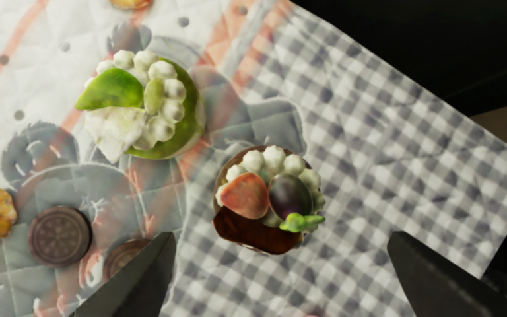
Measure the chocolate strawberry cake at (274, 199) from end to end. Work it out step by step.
True span: about 6.4 cm
Edge pixels: (212, 198), (325, 201)
Span in pixels = sqrt((325 - 212)^2 + (201 - 198)^2) = 113 px
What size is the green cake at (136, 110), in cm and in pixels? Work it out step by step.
True span: about 6.5 cm
Edge pixels: (91, 138), (190, 78)
Span in pixels = sqrt((190 - 91)^2 + (138 - 78)^2) = 116 px
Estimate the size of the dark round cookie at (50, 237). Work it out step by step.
True span: about 4.6 cm
Edge pixels: (27, 237), (92, 237)
Span in pixels = 92 - 27 = 65 px
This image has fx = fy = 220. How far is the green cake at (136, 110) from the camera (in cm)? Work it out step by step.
Depth = focal length * true span / span in pixels = 220 * 6.5 / 116 = 12.3 cm
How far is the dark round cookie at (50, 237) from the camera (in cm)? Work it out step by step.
Depth = focal length * true span / span in pixels = 220 * 4.6 / 65 = 15.6 cm
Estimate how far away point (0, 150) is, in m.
0.170
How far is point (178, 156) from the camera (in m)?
0.169
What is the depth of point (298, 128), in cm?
17.1
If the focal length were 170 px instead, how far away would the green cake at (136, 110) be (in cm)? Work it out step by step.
Depth = focal length * true span / span in pixels = 170 * 6.5 / 116 = 9.5 cm
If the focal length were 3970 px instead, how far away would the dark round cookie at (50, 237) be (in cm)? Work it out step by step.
Depth = focal length * true span / span in pixels = 3970 * 4.6 / 65 = 281.0 cm
